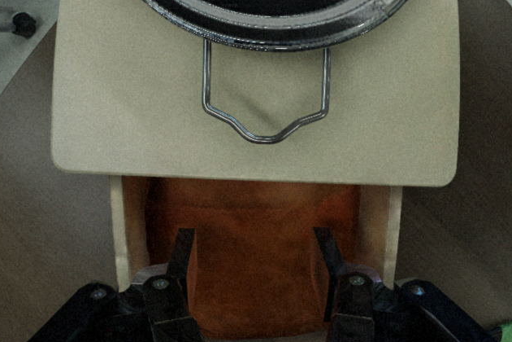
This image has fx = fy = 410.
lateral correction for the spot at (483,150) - right
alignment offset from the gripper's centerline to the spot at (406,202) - right by 10.3cm, then down by 1.8cm
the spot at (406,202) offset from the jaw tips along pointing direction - 7.7cm
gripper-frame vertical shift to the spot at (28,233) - down by 3.8cm
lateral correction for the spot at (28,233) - left by 14.7cm
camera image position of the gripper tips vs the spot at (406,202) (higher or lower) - lower
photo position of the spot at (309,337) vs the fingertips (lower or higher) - lower
